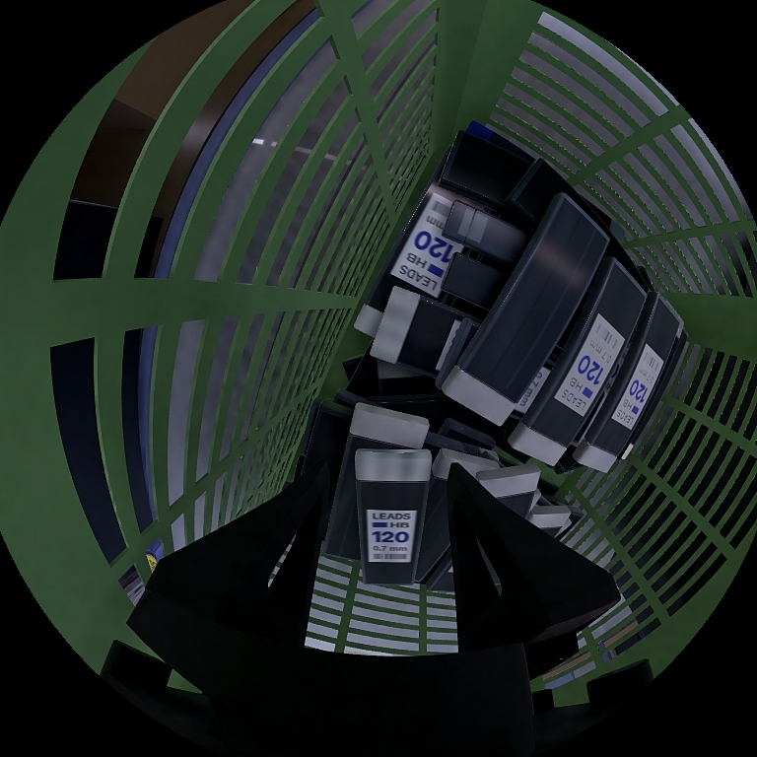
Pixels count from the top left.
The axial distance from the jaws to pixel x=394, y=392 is 52 millimeters.
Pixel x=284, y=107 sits 232 millimeters from the gripper's fingertips.
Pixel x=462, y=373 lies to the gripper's right.
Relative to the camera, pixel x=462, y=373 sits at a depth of 106 millimeters.
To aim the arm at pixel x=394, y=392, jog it 2 millimeters to the right and 8 millimeters up.
